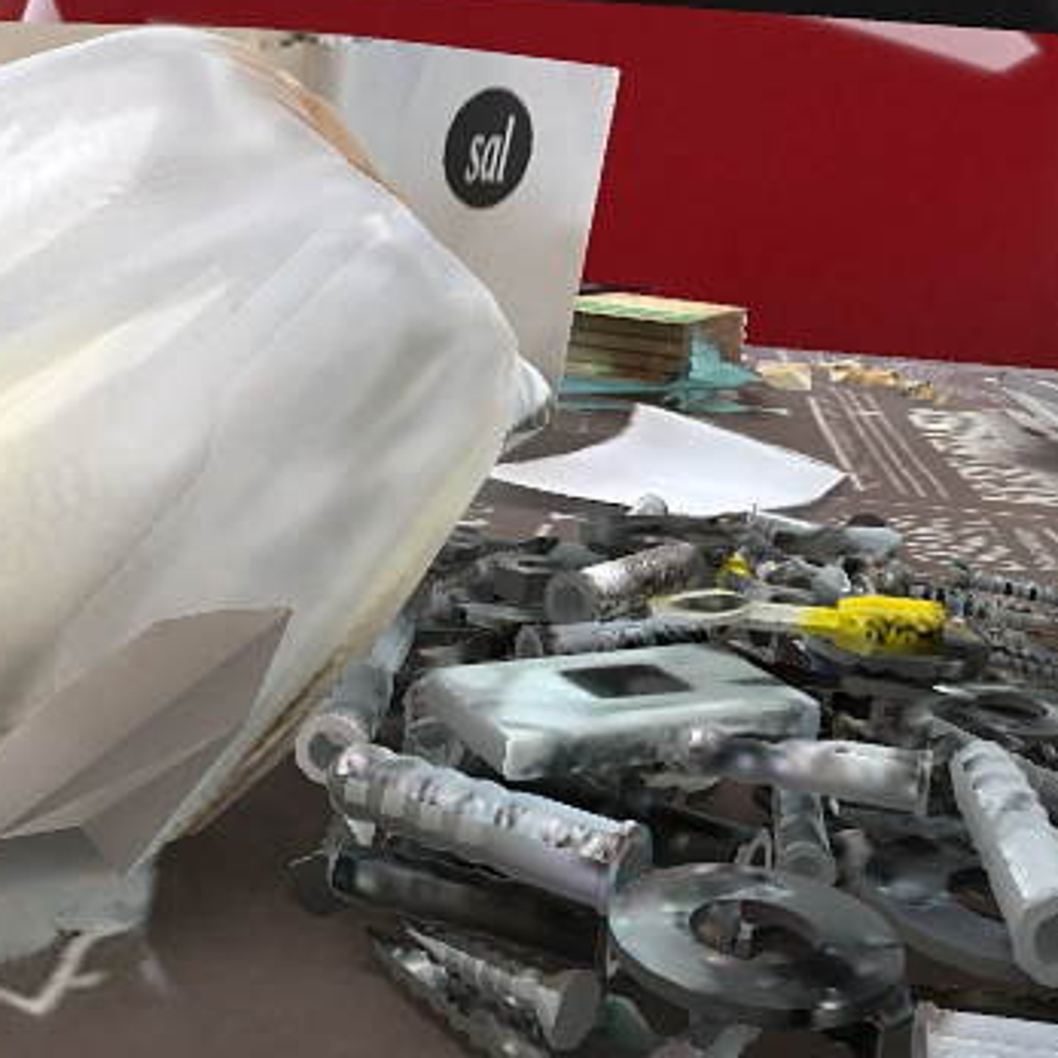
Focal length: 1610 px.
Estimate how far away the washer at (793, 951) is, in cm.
13.0
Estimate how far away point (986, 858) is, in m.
0.147
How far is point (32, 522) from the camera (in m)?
0.146
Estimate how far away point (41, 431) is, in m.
0.149
